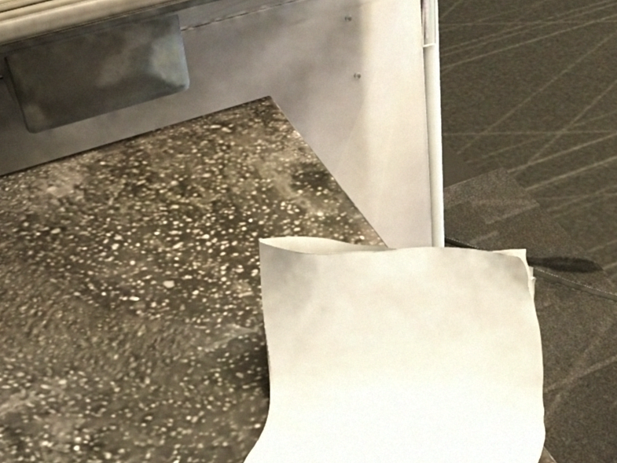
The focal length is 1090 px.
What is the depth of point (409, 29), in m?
1.019
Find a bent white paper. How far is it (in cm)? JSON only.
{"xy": [453, 375], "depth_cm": 40.7}
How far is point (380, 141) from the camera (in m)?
1.081
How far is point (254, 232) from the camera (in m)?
0.517
